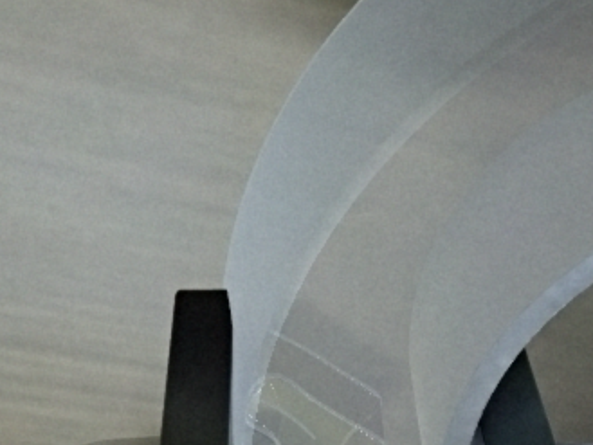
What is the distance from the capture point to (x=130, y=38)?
227mm

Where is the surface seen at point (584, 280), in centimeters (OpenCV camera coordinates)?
(2.8, 0.6, 13.1)

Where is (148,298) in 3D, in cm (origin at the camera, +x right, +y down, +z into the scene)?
(-2.8, 1.4, 25.4)

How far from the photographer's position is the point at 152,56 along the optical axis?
0.228m

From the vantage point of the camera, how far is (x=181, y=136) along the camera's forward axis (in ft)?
0.776

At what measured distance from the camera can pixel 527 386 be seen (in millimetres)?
144

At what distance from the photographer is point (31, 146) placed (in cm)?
23.7

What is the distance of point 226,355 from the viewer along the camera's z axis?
0.147 metres

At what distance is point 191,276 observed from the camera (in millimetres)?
252

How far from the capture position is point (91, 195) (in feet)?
0.794

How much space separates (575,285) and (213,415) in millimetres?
39

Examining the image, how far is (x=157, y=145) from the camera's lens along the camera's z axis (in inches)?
9.34

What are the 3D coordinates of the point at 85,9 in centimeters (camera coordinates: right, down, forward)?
(-3.5, -3.6, 22.4)
